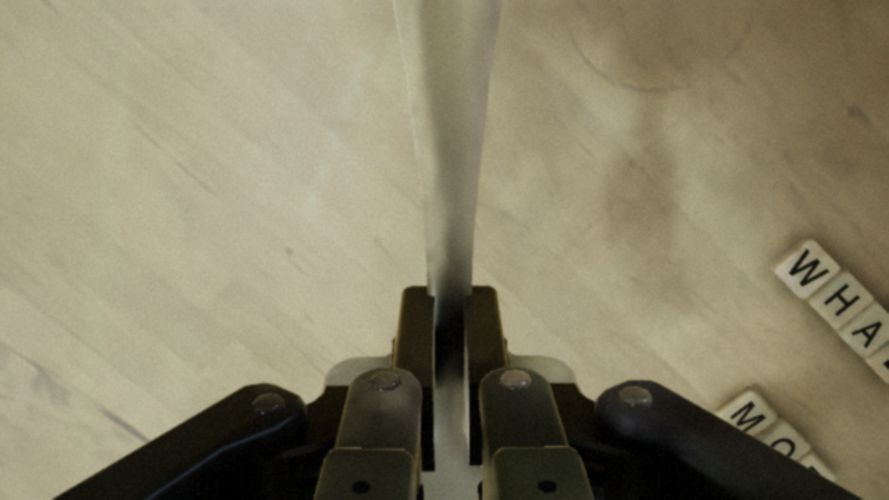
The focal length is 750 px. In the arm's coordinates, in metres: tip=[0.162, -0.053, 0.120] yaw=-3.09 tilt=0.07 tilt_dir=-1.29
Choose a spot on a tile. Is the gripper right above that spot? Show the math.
Tile: pixel (873, 331)
Spot straight below the gripper: (452, 181)
Offset right in the picture ≈ 0.169 m
Offset up in the picture ≈ -0.060 m
Picture right, in the arm's axes = (cos(yaw), sin(yaw)) = (cos(-3.09), sin(-3.09)) = (-0.999, -0.052)
Picture up, in the arm's axes = (-sin(yaw), cos(yaw)) = (0.052, -0.999)
Move = offset right × picture right + offset up × picture up = 0.169 × (-0.999, -0.052) + (-0.060) × (0.052, -0.999) = (-0.172, 0.051) m
Target = tip + move = (0.162, -0.053) + (-0.172, 0.051) = (-0.010, -0.002) m
Distance to move = √((-0.172)² + 0.051²) = 0.179 m
Lined up (within 0.02 m)? 0.179 ≥ 0.02, so no
